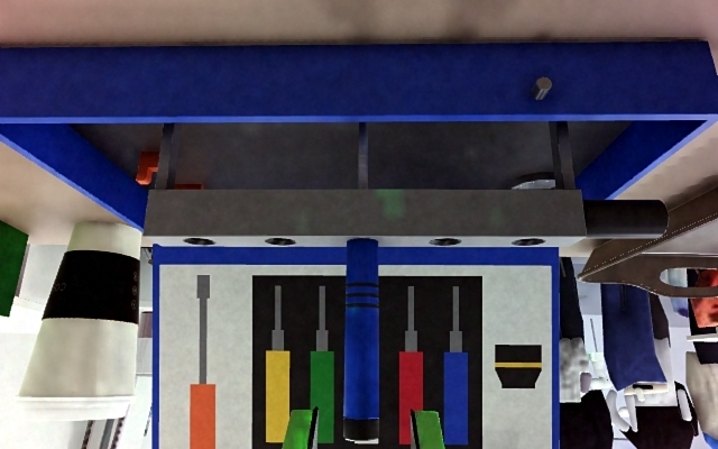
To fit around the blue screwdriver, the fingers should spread 13 millimeters.
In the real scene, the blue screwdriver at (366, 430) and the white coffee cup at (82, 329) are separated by 332 millimeters, point to point.
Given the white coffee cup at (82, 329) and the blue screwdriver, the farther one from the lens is the white coffee cup.
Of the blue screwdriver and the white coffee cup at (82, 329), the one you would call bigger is the white coffee cup.
